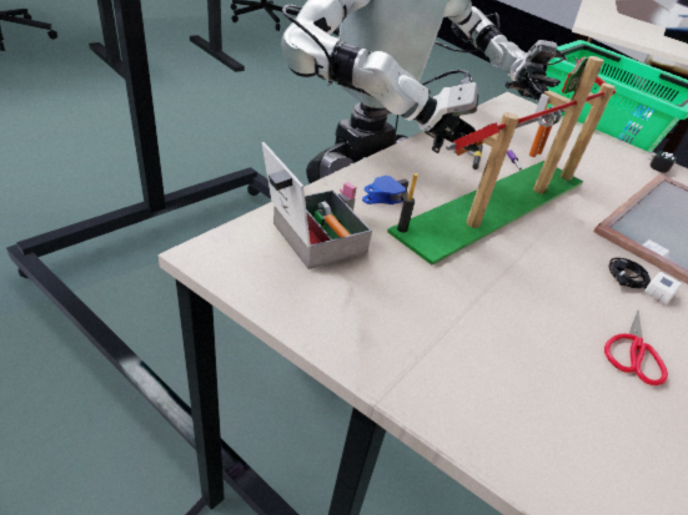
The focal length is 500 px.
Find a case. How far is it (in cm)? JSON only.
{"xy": [312, 246], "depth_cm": 73.9}
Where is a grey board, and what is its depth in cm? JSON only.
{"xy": [686, 223], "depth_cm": 105.0}
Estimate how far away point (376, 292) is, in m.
0.753
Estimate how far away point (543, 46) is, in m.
1.085
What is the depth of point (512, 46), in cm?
121.3
